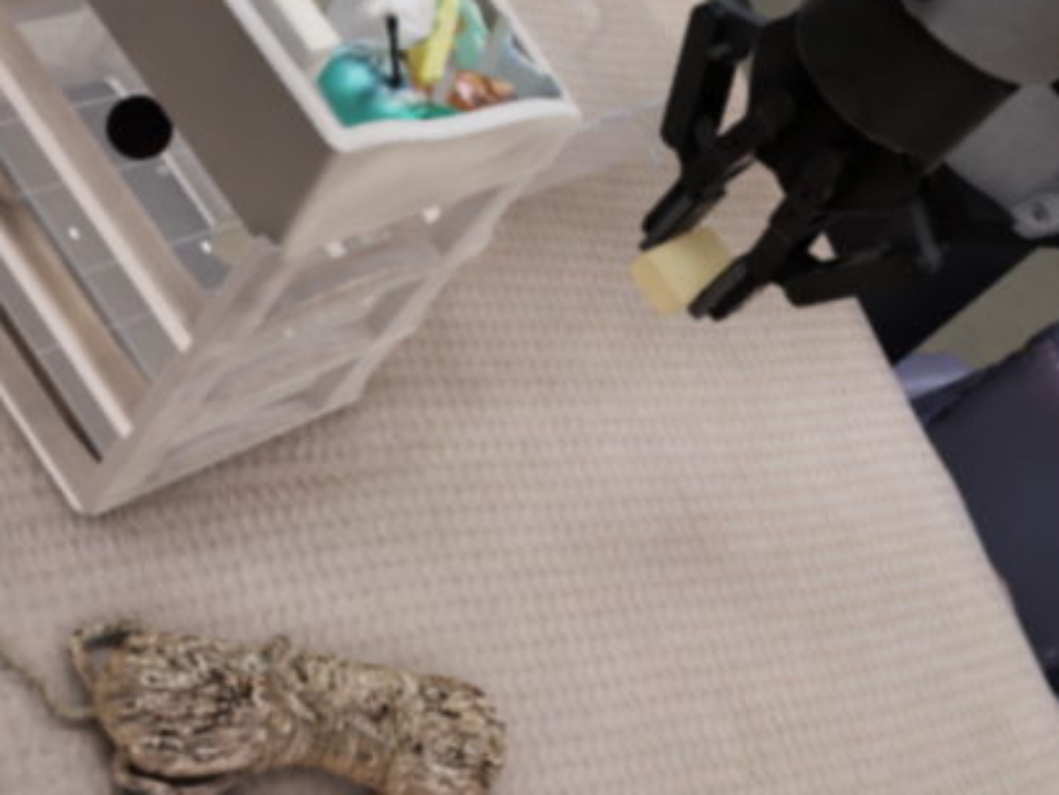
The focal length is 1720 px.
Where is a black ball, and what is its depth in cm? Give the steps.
Pixel: (135, 117)
Opposite edges: (139, 95), (139, 160)
Span in pixels = 160 − 95 = 65 px
Physical span ≈ 2.6 cm
Depth = focal length × physical span ÷ span in pixels = 1720 × 2.6 ÷ 65 = 68.8 cm
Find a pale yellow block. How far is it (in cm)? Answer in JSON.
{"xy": [695, 268], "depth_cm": 67.8}
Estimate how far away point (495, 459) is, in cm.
82.6
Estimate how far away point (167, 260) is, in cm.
61.8
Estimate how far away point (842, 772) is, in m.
0.836
